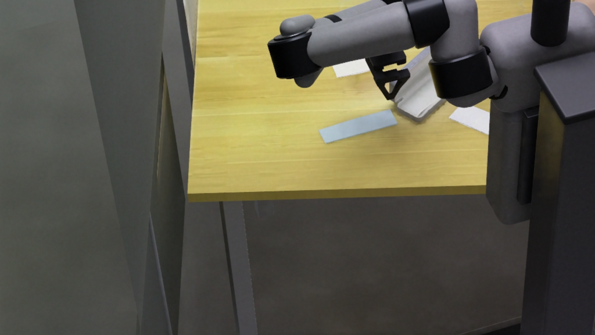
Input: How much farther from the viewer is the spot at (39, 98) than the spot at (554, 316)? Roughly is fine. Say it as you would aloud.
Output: Five feet
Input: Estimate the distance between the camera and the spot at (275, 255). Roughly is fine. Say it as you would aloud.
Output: Thirteen feet
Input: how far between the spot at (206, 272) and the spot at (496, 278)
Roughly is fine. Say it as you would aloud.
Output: Two feet
